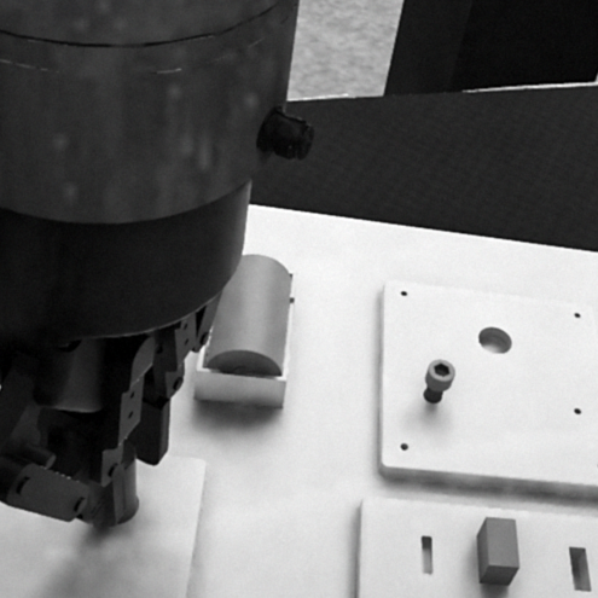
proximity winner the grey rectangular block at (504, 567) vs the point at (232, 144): point at (232, 144)
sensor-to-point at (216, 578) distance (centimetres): 38.8
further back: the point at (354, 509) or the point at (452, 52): point at (452, 52)
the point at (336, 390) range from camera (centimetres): 45.3
